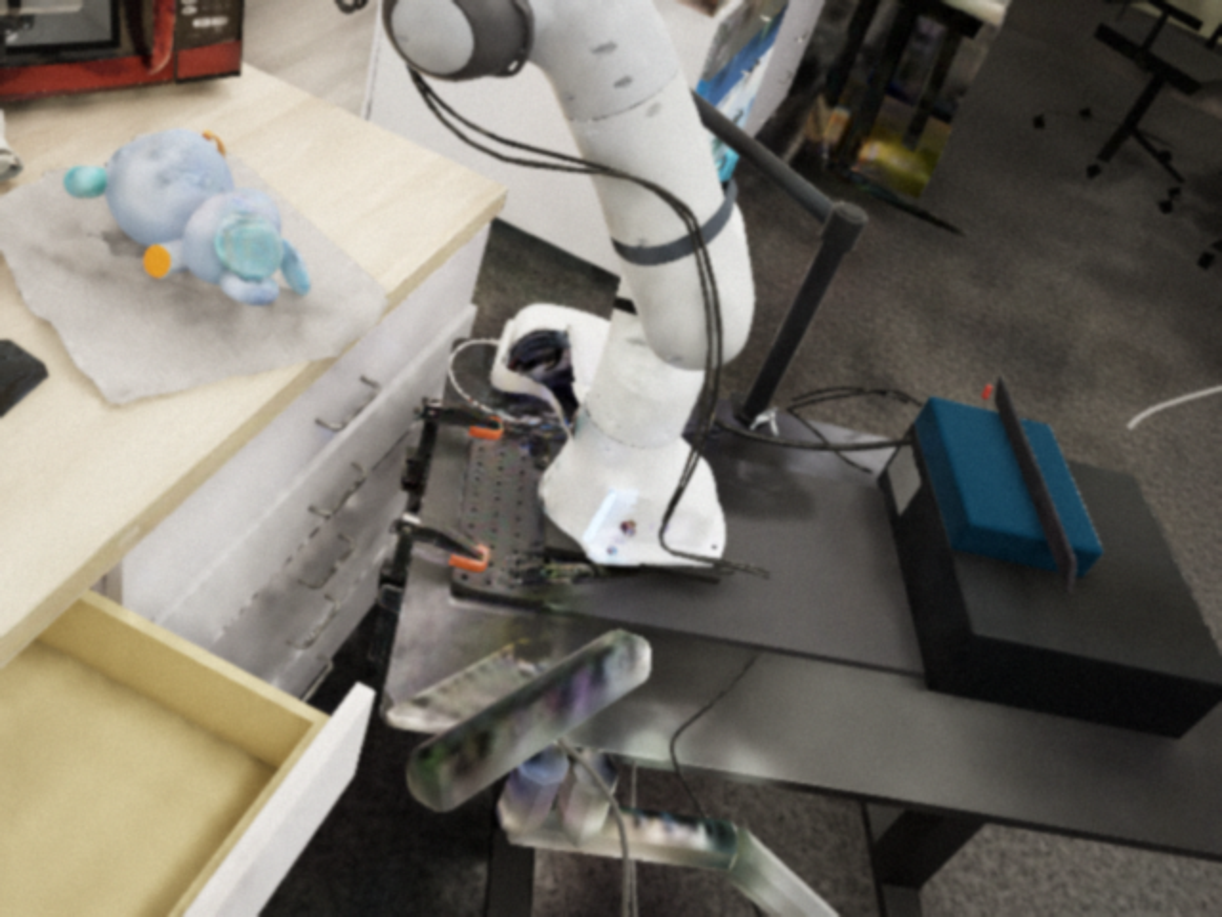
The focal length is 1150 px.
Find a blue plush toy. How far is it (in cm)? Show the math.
Position in the image: (195, 205)
Opposite edges: (147, 272), (234, 185)
Size in the image = sqrt((234 - 147)^2 + (272 - 185)^2) = 123 px
Actual size ≈ 13.4 cm
Depth = focal length * actual size / size in the image = 1150 * 13.4 / 123 = 125.3 cm
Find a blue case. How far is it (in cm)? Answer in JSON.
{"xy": [986, 526], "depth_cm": 130.3}
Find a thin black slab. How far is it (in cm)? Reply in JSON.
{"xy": [1068, 577], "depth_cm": 125.7}
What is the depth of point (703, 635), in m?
1.271
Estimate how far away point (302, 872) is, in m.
1.728
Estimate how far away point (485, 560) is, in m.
1.232
